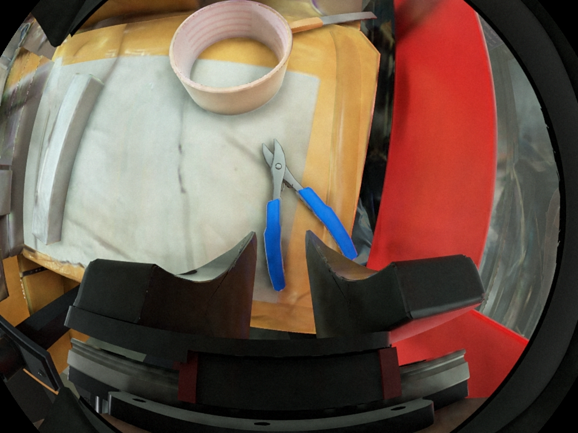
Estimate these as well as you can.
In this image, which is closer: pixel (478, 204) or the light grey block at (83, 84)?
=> pixel (478, 204)
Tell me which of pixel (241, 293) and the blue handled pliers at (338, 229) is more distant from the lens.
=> blue handled pliers at (338, 229)
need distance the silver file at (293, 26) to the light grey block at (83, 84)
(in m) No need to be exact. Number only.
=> 0.20
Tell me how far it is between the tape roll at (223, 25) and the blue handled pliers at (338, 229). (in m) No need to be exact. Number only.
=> 0.20
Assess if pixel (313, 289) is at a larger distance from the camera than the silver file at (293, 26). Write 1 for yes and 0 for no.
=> 0
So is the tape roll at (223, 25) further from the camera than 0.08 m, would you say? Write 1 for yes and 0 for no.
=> 1
